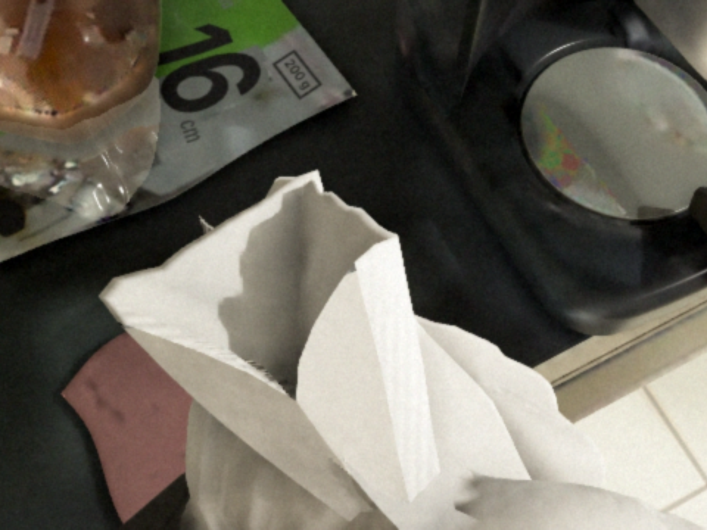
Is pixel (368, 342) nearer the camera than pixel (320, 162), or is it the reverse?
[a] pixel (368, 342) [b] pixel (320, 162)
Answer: a
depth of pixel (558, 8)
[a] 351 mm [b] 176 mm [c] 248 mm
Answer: a
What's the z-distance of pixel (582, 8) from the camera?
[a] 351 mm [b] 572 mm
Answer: a
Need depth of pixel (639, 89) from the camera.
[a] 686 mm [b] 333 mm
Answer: b
